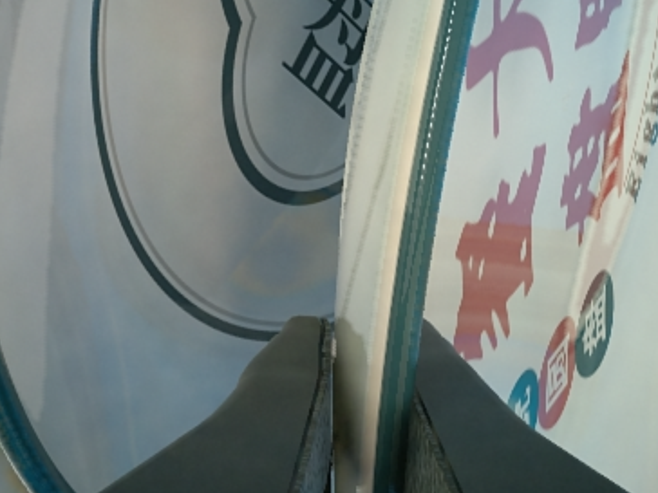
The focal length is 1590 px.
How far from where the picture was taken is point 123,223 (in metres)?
0.229

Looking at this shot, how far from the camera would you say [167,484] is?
0.103 m

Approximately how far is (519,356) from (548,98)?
0.037 meters

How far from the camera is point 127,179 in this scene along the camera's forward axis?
8.97 inches

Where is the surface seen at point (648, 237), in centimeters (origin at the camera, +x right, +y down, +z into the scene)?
(5.3, -0.2, 26.7)

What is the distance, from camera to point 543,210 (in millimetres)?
214

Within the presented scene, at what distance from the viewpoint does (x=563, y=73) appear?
8.19 inches

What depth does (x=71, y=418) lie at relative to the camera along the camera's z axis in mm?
217

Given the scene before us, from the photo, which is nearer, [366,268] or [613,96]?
[366,268]

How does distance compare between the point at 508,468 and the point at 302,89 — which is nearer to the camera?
the point at 508,468

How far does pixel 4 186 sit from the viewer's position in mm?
195

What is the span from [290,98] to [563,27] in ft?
0.200

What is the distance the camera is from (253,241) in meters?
0.257

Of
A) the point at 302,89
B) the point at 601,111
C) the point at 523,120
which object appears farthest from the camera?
the point at 302,89

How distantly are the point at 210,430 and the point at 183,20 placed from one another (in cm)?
12.3

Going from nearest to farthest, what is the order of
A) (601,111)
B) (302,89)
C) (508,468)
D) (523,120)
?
1. (508,468)
2. (523,120)
3. (601,111)
4. (302,89)

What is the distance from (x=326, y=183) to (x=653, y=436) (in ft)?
0.230

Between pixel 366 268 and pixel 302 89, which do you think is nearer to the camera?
pixel 366 268

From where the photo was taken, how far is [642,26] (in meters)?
0.240

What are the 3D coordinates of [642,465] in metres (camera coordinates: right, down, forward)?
(0.053, 0.037, 0.267)

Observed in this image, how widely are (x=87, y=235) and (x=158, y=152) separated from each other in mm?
19

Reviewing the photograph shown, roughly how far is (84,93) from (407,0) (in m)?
0.098

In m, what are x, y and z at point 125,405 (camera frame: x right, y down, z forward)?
(-0.030, 0.023, 0.233)
